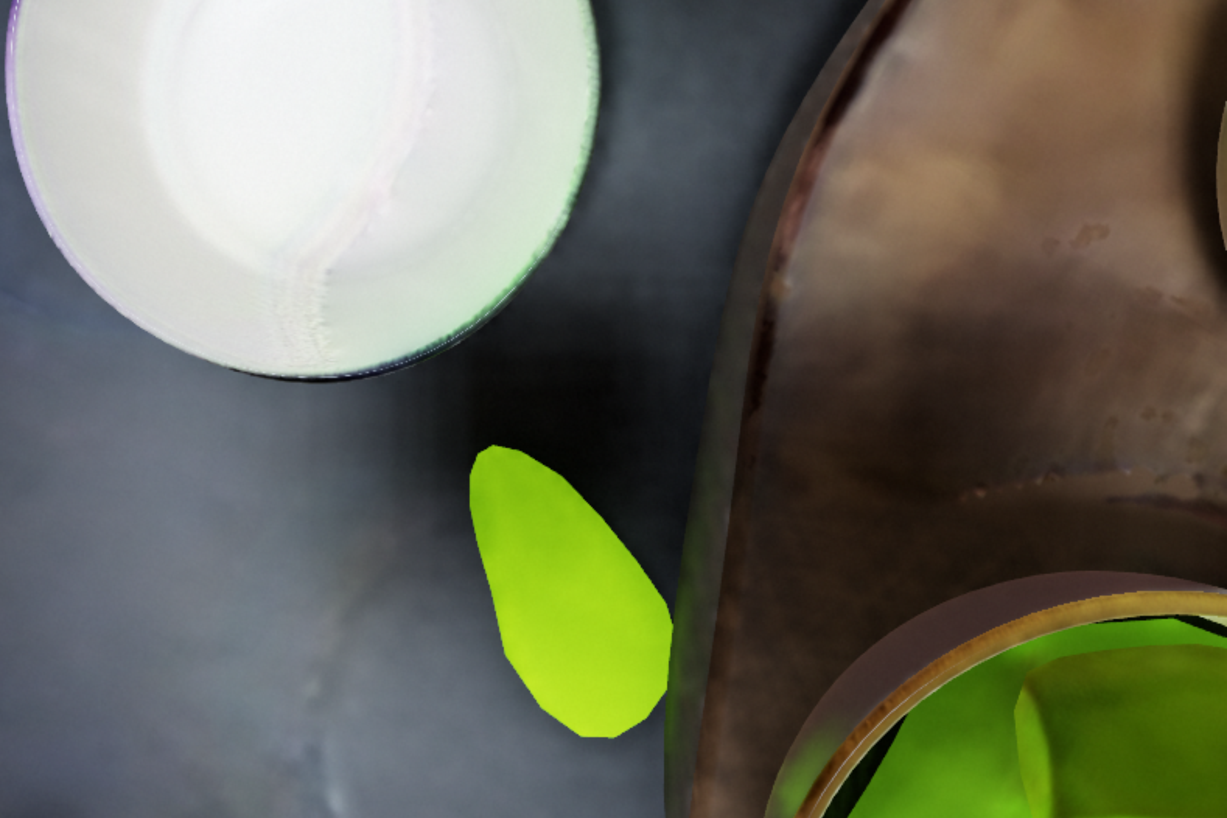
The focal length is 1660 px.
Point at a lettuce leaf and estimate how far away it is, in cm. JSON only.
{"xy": [587, 580], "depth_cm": 37.0}
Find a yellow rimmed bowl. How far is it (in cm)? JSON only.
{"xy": [985, 616], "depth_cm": 24.4}
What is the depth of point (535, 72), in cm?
34.4
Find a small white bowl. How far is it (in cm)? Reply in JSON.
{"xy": [212, 117], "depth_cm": 36.1}
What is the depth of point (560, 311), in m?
0.366
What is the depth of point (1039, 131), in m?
0.278
